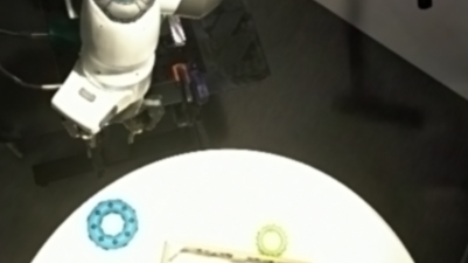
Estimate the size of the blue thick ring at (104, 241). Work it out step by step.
Physical span ≈ 9.4 cm
Edge pixels: (87, 227), (137, 221)
Apparent span = √((137 − 87)² + (227 − 221)²) = 50 px
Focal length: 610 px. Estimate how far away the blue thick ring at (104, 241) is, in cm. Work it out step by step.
Distance = focal length × physical span / apparent span = 610 × 9.4 / 50 = 114.7 cm
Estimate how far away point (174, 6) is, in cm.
73.8
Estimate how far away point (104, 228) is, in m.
1.212
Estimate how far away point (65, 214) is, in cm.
219.8
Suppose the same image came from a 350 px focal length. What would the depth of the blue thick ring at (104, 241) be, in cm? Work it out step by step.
Distance = focal length × physical span / apparent span = 350 × 9.4 / 50 = 65.8 cm
